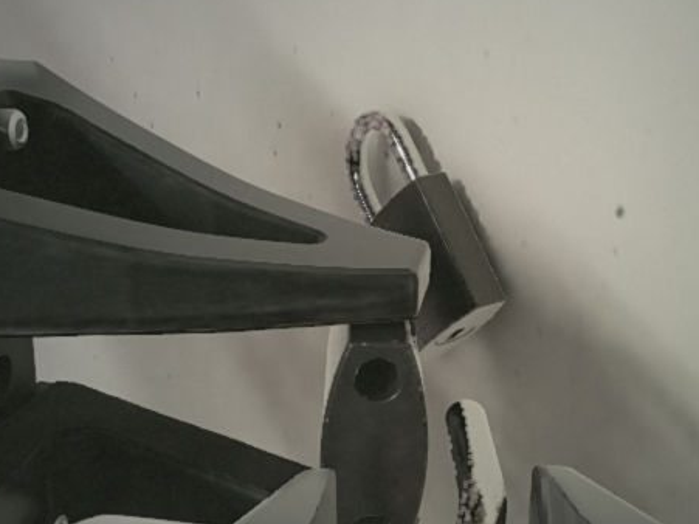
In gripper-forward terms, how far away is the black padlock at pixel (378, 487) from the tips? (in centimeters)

Roughly 1.1 centimeters.

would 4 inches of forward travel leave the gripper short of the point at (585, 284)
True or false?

False.

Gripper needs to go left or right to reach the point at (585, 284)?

Right.

